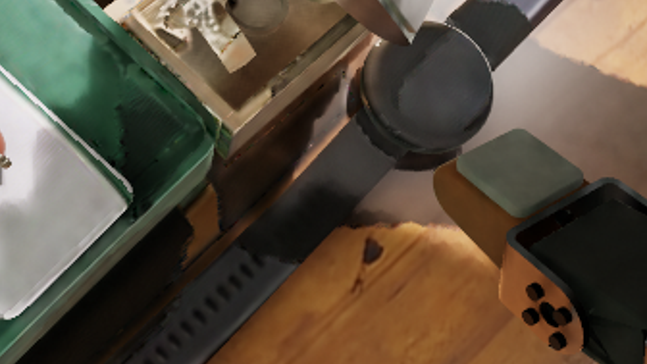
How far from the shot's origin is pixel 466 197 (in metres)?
0.202

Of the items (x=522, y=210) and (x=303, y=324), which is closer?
(x=522, y=210)

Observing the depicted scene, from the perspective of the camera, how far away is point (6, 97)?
8.70 inches

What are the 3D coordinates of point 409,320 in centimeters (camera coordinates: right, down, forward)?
(2.8, 4.5, 27.1)

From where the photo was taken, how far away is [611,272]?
0.173 meters

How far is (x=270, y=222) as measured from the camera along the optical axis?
266 millimetres

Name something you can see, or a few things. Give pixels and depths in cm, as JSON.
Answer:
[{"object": "black smartwatch", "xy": [443, 66], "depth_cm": 27.7}]

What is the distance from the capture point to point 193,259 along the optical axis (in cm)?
26.4

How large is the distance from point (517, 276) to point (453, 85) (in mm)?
105

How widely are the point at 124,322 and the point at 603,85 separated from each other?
0.186m

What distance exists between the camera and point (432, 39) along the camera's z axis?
0.914 ft

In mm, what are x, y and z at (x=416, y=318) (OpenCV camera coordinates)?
(31, 45, 272)

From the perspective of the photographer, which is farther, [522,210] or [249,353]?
[249,353]

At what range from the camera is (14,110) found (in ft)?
0.724

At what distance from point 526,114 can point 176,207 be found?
126 mm

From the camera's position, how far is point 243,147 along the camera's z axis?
0.274 meters
